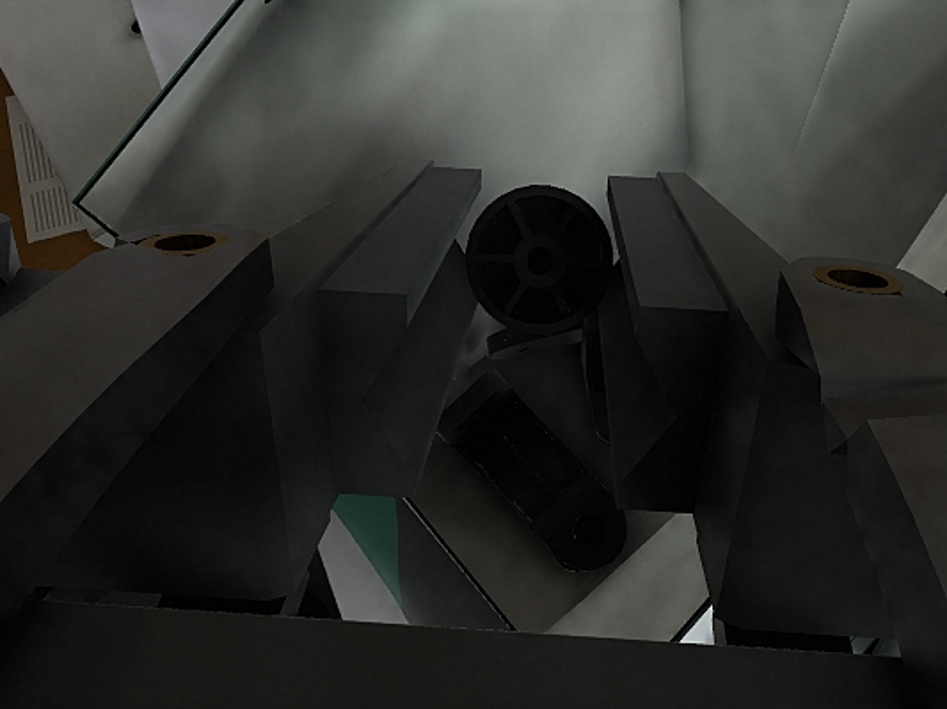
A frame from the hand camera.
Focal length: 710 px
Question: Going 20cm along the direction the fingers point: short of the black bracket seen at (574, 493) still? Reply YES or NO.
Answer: NO

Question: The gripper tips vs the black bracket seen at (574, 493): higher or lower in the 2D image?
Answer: higher

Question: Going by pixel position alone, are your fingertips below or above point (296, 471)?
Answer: above

